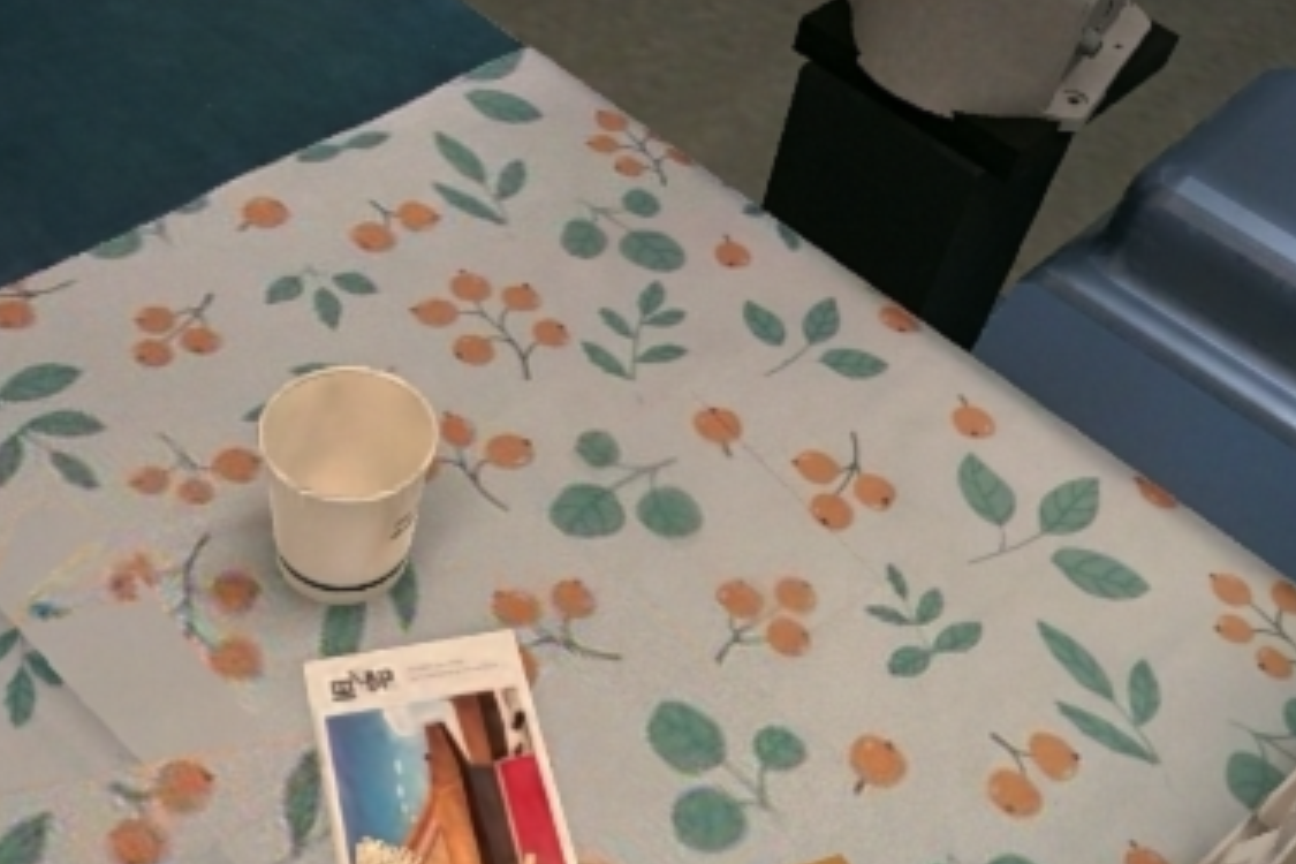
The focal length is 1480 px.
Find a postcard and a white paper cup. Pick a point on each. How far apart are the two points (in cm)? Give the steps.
Postcard: pixel (482, 782), depth ≈ 60.2 cm
White paper cup: pixel (350, 533), depth ≈ 60.3 cm
Offset across the image ≈ 11.5 cm
Depth offset = 60.3 − 60.2 = 0.1 cm
Distance = √(offset across the image² + depth offset²) = √(11.5² + 0.1²) = 11.5 cm
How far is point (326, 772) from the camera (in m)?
0.597
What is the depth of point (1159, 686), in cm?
67.9
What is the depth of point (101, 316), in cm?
73.8
